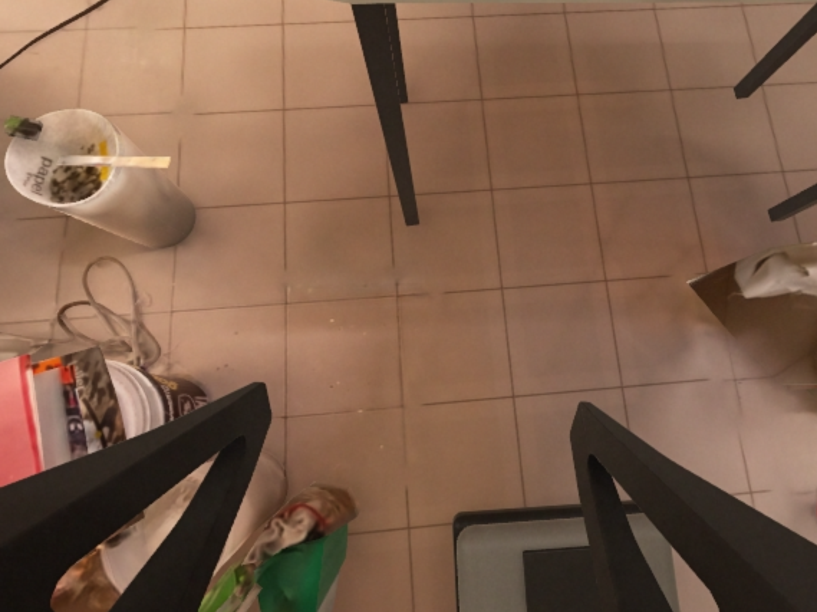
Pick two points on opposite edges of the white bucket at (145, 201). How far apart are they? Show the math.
Actual span: about 23.1 cm
Edges: (80, 219), (117, 127)
Span in pixels = sqrt((117 - 80)^2 + (219 - 127)^2) = 99 px
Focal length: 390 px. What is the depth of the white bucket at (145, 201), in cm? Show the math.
Depth = focal length * actual span / span in pixels = 390 * 23.1 / 99 = 91.0 cm
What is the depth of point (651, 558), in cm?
83.7
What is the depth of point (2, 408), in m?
0.631
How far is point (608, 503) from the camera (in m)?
0.100
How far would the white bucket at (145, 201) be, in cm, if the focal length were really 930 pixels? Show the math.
Depth = focal length * actual span / span in pixels = 930 * 23.1 / 99 = 217.0 cm
